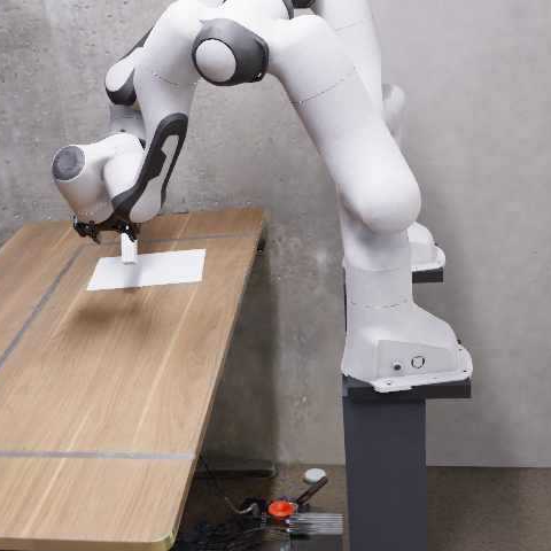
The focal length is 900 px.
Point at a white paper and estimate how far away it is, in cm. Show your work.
Location: (141, 276)
Edge pixels: (93, 274), (203, 264)
Apparent size = √((203 - 93)² + (274 - 264)²) = 110 px
True size ≈ 27.9 cm
Distance from the camera = focal length × true size / apparent size = 900 × 27.9 / 110 = 228.3 cm
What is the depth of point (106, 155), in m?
1.68
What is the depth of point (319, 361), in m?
2.75
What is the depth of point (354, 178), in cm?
139.7
